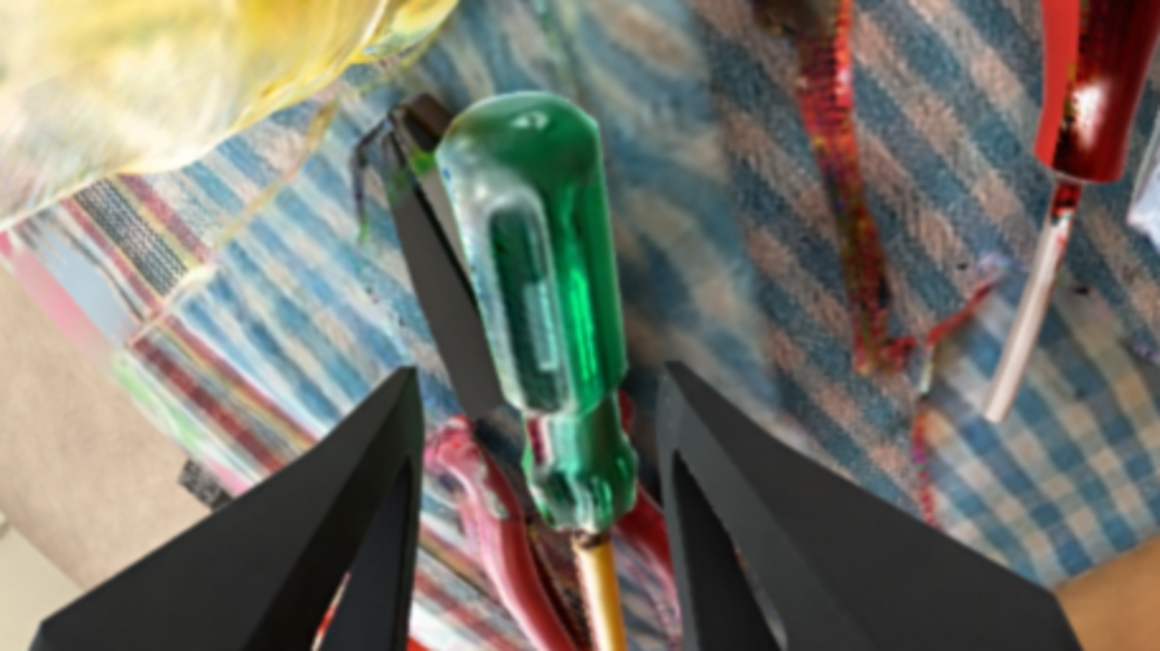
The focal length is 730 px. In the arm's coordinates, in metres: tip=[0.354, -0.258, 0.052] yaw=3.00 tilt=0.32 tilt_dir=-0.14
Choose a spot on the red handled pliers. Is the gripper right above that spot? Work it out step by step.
Red handled pliers: at (421, 240)
Spot straight below the gripper: (564, 338)
Offset right in the image ~ -0.027 m
Offset up in the image ~ 0.016 m
Image right, in the arm's axes = (cos(yaw), sin(yaw)) = (cos(3.00), sin(3.00)) = (-0.990, 0.141)
Image up, in the arm's axes = (-sin(yaw), cos(yaw)) = (-0.141, -0.990)
Move = offset right * image right + offset up * image up = -0.027 * (-0.990, 0.141) + 0.016 * (-0.141, -0.990) = (0.024, -0.020) m
Goal = tip + move = (0.354, -0.258) + (0.024, -0.020) = (0.378, -0.278) m
Distance to move = sqrt(0.024**2 + (-0.020)**2) = 0.031 m
Lined up (within 0.02 m)? 0.031 >= 0.02, so no
